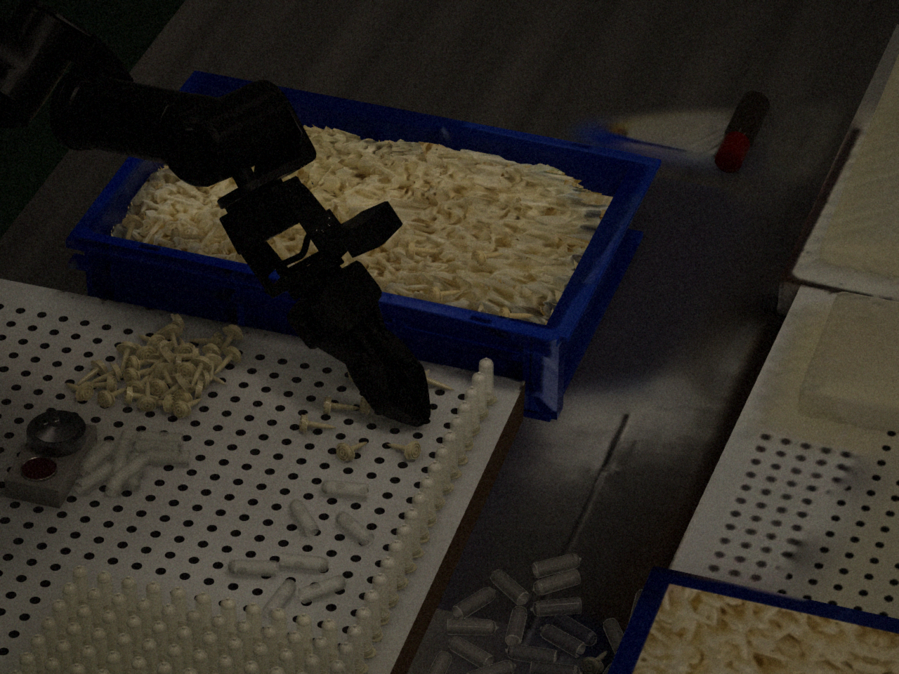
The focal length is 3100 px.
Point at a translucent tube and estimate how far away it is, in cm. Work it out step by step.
Pixel: (548, 605)
Edge pixels: (530, 608), (581, 605)
Apparent span = sqrt((581 - 530)**2 + (608 - 605)**2) = 51 px
True span ~ 4.9 cm
Distance from the camera = focal length * true span / apparent span = 3100 * 4.9 / 51 = 297.8 cm
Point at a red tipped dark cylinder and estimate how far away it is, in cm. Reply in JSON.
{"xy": [750, 113], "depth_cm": 360.4}
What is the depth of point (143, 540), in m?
2.975
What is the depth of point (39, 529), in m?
2.987
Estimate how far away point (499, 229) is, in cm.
333.6
